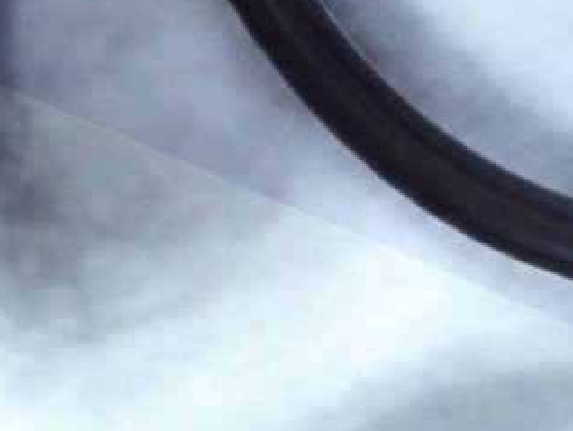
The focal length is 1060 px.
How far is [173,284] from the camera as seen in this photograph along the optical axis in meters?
0.111

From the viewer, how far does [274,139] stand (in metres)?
0.103

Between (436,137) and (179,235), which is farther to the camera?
(179,235)

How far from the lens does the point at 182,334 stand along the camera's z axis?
4.49 inches

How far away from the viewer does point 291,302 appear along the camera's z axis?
112 mm

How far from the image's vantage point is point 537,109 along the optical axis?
0.331 feet

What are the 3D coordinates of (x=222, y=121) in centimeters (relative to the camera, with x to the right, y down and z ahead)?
(-0.6, -0.9, 10.3)

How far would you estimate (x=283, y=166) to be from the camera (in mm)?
105

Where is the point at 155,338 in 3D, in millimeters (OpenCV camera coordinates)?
(-14, 13, 114)

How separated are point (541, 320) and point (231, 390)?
0.112 ft

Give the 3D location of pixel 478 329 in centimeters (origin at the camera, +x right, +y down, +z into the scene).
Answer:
(2.0, 1.2, 11.2)

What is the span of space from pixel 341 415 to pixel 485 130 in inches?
1.44

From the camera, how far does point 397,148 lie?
0.283 feet

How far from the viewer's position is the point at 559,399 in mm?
116

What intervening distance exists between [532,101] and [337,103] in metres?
0.024

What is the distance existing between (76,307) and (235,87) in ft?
0.100

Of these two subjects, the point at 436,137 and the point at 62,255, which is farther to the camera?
the point at 62,255

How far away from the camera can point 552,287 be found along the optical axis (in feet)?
0.359

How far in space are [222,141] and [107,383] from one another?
0.032 meters
